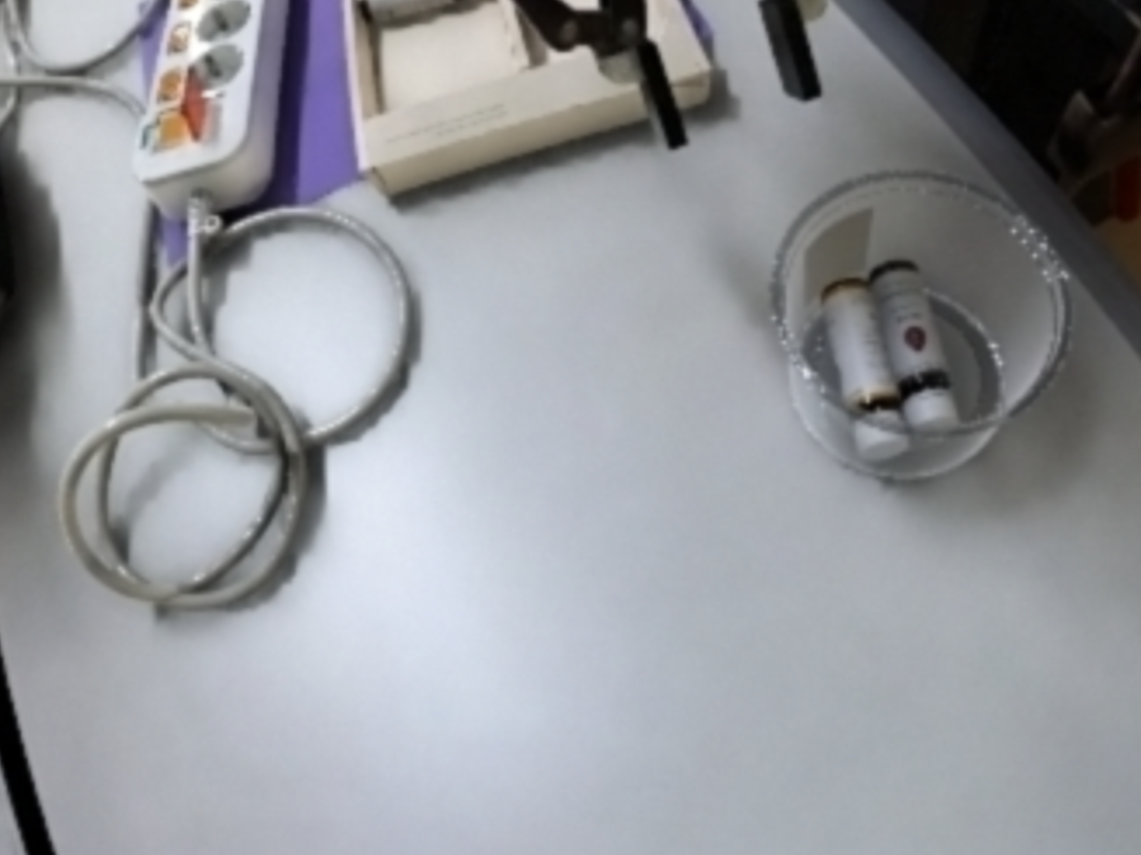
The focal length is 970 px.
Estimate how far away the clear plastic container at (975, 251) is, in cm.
39.3
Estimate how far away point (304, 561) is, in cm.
40.3
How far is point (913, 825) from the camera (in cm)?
34.4
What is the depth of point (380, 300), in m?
0.46
